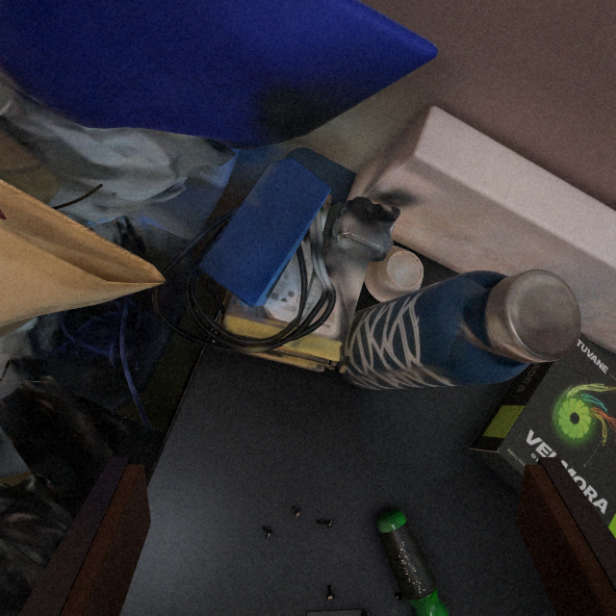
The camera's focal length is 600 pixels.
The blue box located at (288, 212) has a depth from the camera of 45.7 cm.
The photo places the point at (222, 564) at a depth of 50.1 cm.
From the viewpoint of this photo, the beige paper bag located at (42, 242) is 40.4 cm away.
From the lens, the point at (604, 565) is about 9.3 cm away.
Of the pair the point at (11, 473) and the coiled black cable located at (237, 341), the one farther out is the point at (11, 473).
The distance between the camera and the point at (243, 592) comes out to 50.3 cm.
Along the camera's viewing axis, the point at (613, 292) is 52.5 cm out.
